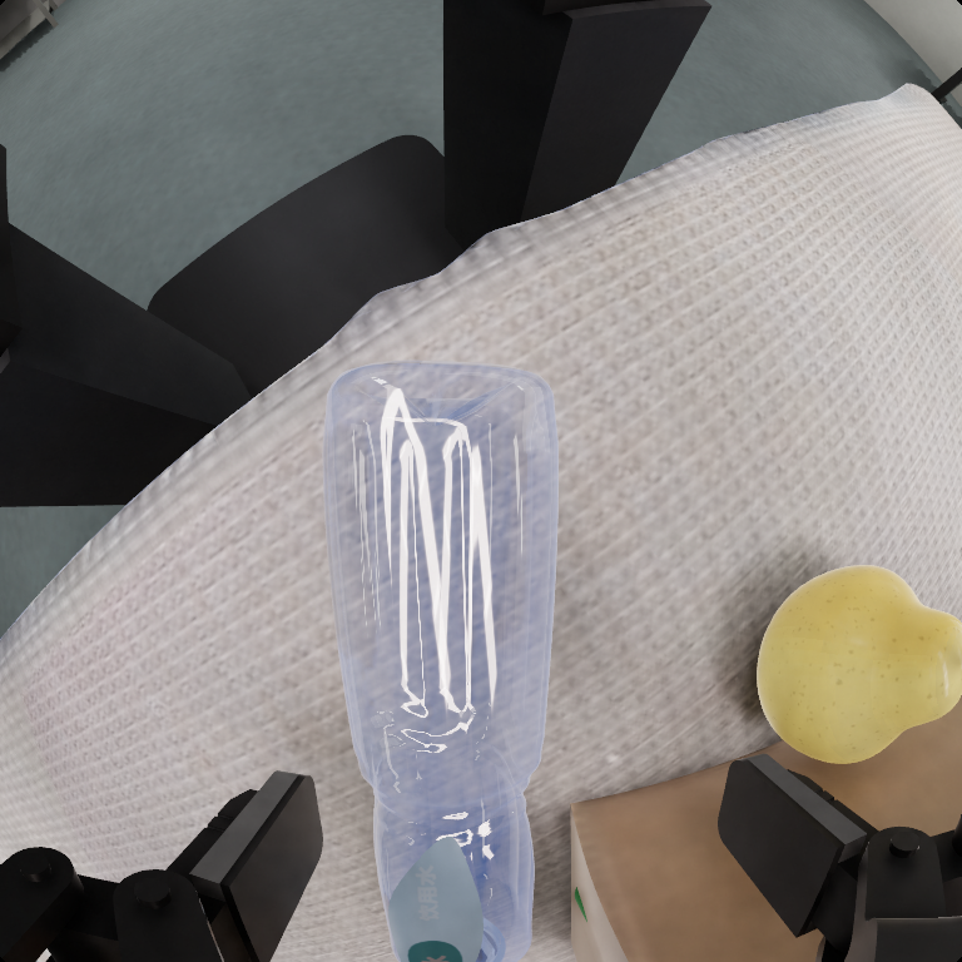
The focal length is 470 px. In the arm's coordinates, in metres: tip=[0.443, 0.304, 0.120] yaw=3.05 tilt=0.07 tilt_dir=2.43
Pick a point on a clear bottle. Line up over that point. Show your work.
Clear bottle: pixel (406, 635)
Where the gripper would land: (514, 757)
Offset right in the picture: about -0.024 m
Offset up in the picture: about 0.035 m
Picture right, in the arm's axes = (cos(yaw), sin(yaw)) = (cos(3.05), sin(3.05)) = (-0.996, 0.091)
Picture up, in the arm's axes = (-sin(yaw), cos(yaw)) = (-0.091, -0.996)
Move = offset right * picture right + offset up * picture up = -0.024 * (-0.996, 0.091) + 0.035 * (-0.091, -0.996) = (0.021, -0.037) m
New position = tip + move = (0.443, 0.304) + (0.021, -0.037) = (0.464, 0.267) m
Distance to move = sqrt(0.021^2 + (-0.037)^2) = 0.043 m
Lined up to begin with (within 0.02 m)? 0.043 >= 0.02, so no
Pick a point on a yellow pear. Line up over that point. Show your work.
Yellow pear: pixel (832, 633)
Where the gripper would land: (514, 757)
Offset right in the picture: about 0.103 m
Offset up in the picture: about 0.020 m
Picture right, in the arm's axes = (cos(yaw), sin(yaw)) = (cos(3.05), sin(3.05)) = (-0.996, 0.091)
Picture up, in the arm's axes = (-sin(yaw), cos(yaw)) = (-0.091, -0.996)
Move = offset right * picture right + offset up * picture up = 0.103 * (-0.996, 0.091) + 0.020 * (-0.091, -0.996) = (-0.104, -0.011) m
New position = tip + move = (0.443, 0.304) + (-0.104, -0.011) = (0.339, 0.293) m
Distance to move = sqrt((-0.104)^2 + (-0.011)^2) = 0.105 m
Lined up to begin with (within 0.02 m)? 0.105 >= 0.02, so no
